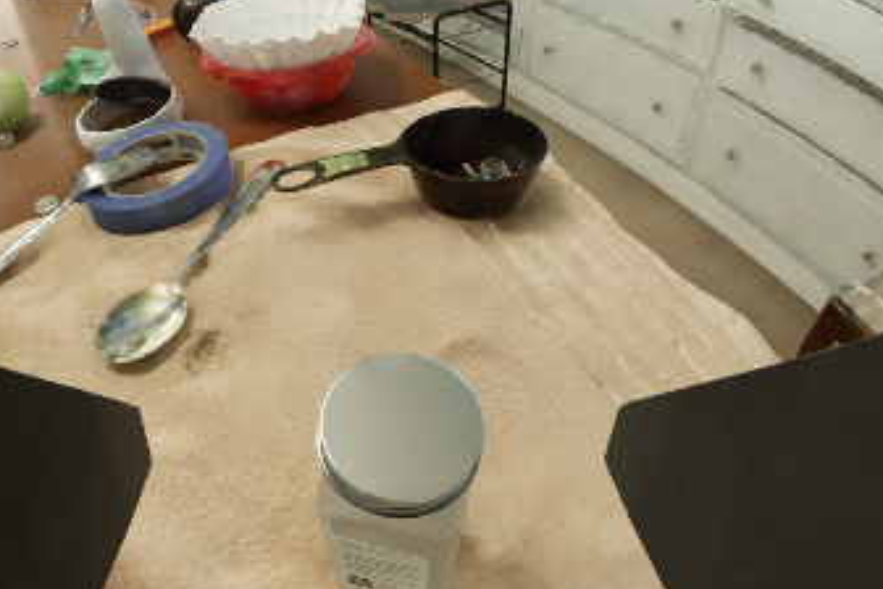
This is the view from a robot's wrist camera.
For alignment with the black measuring cup @ (x=445, y=156), would you move the gripper left or right?
[a] left [b] right
Answer: [b]
Work out how far the jar lid @ (x=406, y=429) is from the camera's viewpoint.
[a] 10.6 inches [b] 18.8 inches [c] 6.0 inches [d] 33.4 inches
Answer: [c]
How much does the wrist need to advance for the fingertips to be even with the metal spoon @ (x=127, y=161)?
[a] 12.8 inches [b] 9.1 inches [c] 6.4 inches
Answer: [a]
To get my fingers lined up with the metal spoon @ (x=127, y=161), which way and how far do I move sideways?
[a] left by 6.2 inches [b] right by 6.2 inches
Answer: [a]
If you want to line up with pixel (x=513, y=382), is it a left or a right move?
[a] left [b] right
Answer: [b]
How far left/right must the TCP travel to sit in line with the jar lid @ (x=406, y=429)?
Answer: Right by 0.3 inches
How far in the gripper's pointing direction does pixel (x=513, y=382) lie beyond the fingertips?
[a] 21.7 inches [b] 6.4 inches [c] 9.7 inches [d] 14.5 inches
Answer: [b]
